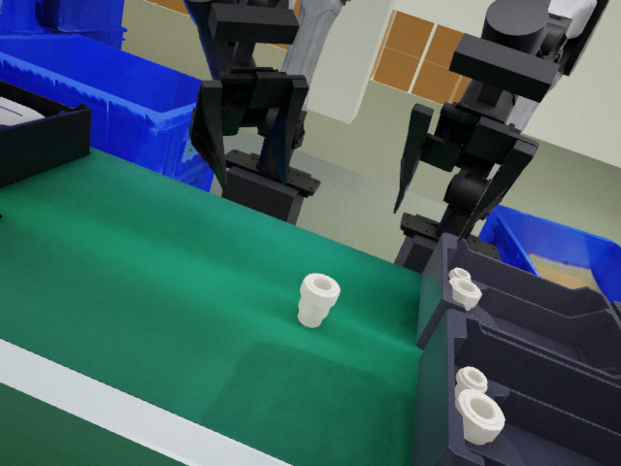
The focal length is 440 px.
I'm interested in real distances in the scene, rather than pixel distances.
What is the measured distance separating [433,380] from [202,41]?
475mm

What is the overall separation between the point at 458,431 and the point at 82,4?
54.94 inches

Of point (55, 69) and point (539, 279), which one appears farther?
point (55, 69)

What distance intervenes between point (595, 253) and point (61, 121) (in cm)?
122.6

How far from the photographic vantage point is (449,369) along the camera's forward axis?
1.363ft

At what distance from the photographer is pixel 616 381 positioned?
506 millimetres

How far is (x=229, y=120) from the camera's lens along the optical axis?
537 millimetres

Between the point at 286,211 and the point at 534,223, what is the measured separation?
2.191ft

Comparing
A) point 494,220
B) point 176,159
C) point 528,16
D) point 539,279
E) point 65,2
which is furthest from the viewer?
point 65,2

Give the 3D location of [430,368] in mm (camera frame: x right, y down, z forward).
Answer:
(128, 144, 472)

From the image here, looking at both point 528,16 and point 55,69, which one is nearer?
point 528,16

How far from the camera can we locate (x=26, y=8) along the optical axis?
3.488 ft

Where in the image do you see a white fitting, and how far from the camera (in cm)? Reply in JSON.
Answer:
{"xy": [312, 315], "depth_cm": 51.8}

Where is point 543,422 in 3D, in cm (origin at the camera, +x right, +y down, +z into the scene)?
(24.9, 20.2, 47.3)

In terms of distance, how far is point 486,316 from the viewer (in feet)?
1.904

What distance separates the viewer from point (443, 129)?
1.638 ft

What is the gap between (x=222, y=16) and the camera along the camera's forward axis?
440 millimetres

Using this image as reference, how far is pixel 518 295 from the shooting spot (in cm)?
70.1
